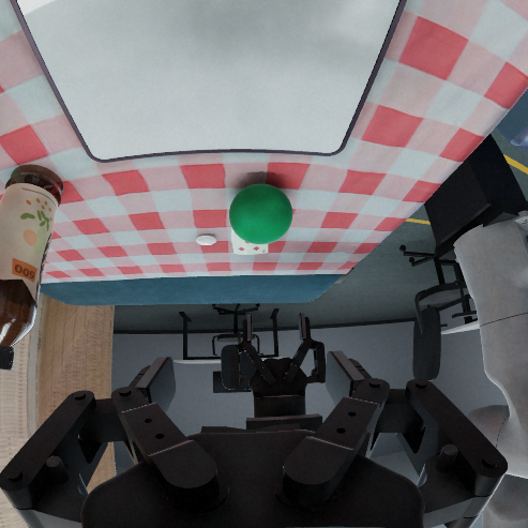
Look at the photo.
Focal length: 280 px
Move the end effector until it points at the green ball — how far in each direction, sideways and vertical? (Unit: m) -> Left by 0.000 m and up by 0.093 m.
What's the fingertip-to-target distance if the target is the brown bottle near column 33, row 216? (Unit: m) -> About 0.221 m.
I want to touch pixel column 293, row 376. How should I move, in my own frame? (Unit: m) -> Right by 0.063 m, down by 0.112 m and forward by 0.210 m.
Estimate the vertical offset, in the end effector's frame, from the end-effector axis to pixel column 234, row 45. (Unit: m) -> Up by 0.191 m.
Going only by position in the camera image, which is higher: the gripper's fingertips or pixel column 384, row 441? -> The gripper's fingertips.
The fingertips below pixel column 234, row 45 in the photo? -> Yes.
